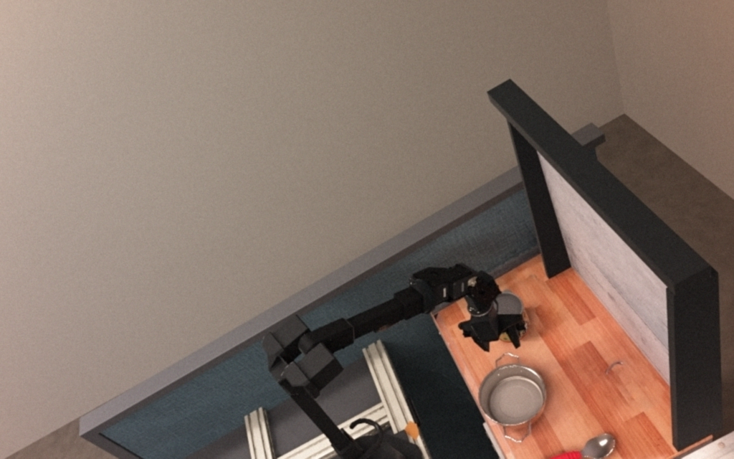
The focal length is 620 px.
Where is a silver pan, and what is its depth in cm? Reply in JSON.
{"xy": [520, 403], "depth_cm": 101.8}
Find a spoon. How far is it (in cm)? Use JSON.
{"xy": [593, 448], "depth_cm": 92.6}
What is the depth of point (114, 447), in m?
1.141
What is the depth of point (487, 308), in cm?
92.1
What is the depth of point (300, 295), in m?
1.096
